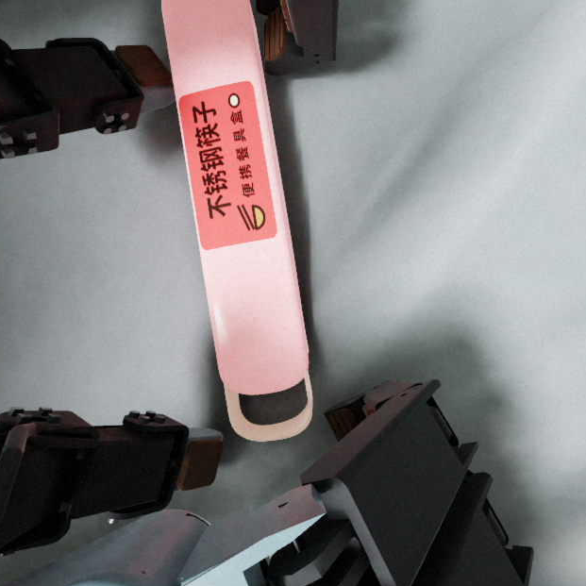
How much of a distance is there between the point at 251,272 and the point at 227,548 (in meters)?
0.10

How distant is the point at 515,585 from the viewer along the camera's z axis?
2.82 inches

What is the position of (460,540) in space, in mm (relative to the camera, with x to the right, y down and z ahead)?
(35, 52, 68)

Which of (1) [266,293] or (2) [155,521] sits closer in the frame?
(2) [155,521]

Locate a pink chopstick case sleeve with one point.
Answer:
(251, 323)

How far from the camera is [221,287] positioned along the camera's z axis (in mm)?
144

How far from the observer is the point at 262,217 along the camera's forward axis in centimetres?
14.3

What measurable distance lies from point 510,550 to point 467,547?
0.03 m

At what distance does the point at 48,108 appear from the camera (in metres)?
0.12

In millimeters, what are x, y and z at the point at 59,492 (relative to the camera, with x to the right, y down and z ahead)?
(-74, 63, 103)

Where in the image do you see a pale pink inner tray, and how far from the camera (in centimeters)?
(287, 426), 15.1 centimeters

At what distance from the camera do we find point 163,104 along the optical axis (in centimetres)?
16.0

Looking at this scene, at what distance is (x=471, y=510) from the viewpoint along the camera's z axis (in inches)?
2.98

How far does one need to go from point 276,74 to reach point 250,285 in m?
0.10

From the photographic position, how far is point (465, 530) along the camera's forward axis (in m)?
0.07

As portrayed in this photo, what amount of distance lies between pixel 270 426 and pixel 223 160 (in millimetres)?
124

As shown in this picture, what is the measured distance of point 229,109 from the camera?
0.475 ft

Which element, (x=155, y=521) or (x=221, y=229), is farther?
(x=221, y=229)

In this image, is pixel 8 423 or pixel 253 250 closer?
pixel 8 423
